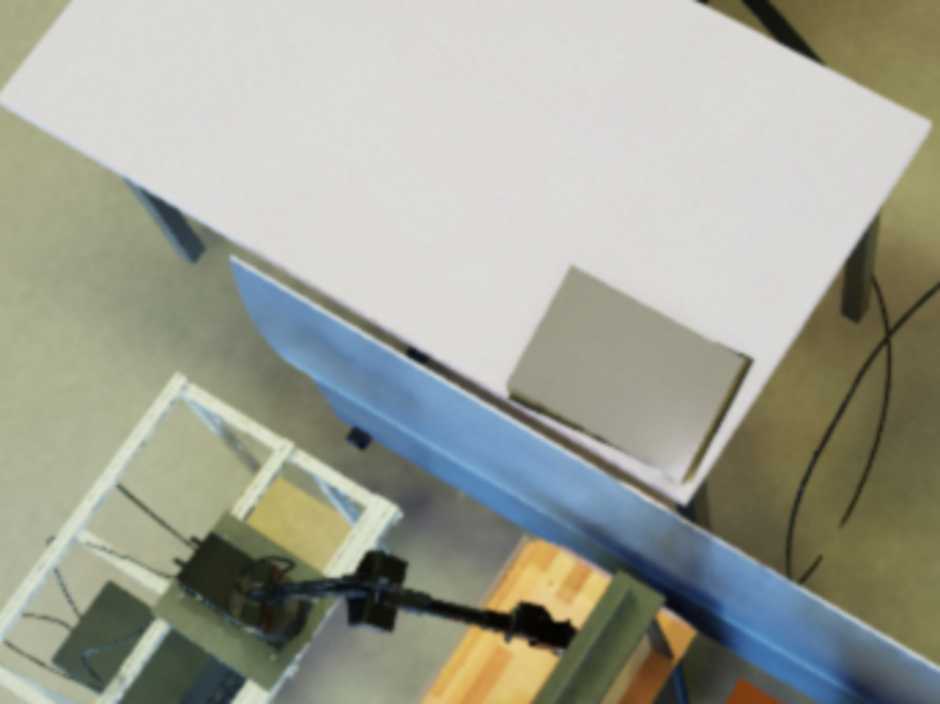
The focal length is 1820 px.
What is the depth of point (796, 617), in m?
2.621
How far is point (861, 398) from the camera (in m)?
3.364
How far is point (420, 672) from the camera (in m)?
3.287
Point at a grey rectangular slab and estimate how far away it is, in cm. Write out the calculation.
Location: (612, 360)
Endpoints: (534, 328), (720, 425)
Apparent size = sqrt((720 - 534)^2 + (425 - 328)^2) = 210 px
True size: about 31.2 cm
Depth = focal length * true size / apparent size = 1820 * 31.2 / 210 = 270.4 cm
